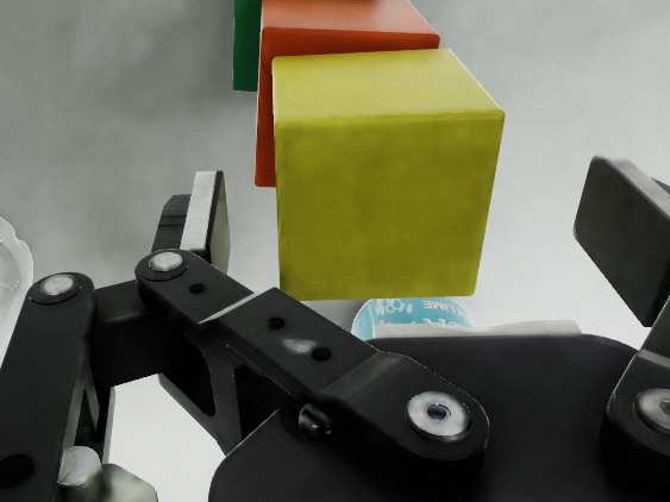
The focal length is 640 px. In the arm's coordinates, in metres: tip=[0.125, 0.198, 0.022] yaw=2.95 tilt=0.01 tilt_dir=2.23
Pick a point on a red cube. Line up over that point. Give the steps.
Red cube: at (333, 30)
Where the gripper would land: (376, 133)
Gap right in the picture ≈ -0.013 m
Gap up in the picture ≈ 0.031 m
Picture right, in the arm's axes = (cos(yaw), sin(yaw)) = (cos(2.95), sin(2.95)) = (-0.982, 0.190)
Picture up, in the arm's axes = (-sin(yaw), cos(yaw)) = (-0.190, -0.982)
Move = gap right · picture right + gap up · picture up = -0.013 · (-0.982, 0.190) + 0.031 · (-0.190, -0.982) = (0.007, -0.033) m
Target = tip + move = (0.125, 0.198) + (0.007, -0.033) = (0.132, 0.165) m
Distance to move = √(0.007² + (-0.033)²) = 0.034 m
Lined up before moving (within 0.02 m)? 0.034 ≥ 0.02, so no
